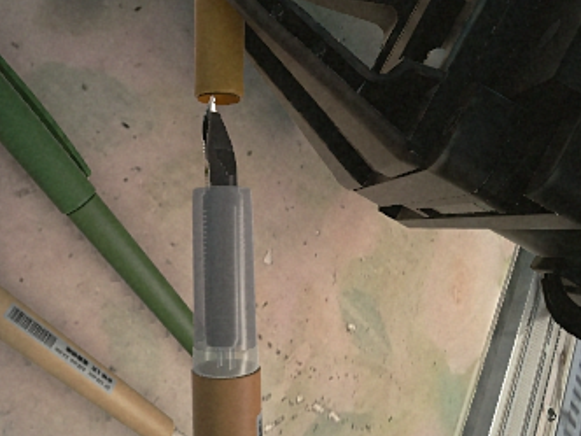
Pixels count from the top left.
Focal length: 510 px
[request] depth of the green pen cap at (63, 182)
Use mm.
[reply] about 149 millimeters
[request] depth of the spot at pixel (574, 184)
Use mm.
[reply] about 91 millimeters
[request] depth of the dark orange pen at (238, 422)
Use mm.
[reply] about 82 millimeters
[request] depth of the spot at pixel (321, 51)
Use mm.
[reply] about 116 millimeters
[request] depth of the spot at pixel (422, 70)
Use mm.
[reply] about 110 millimeters
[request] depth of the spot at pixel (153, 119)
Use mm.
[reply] about 183 millimeters
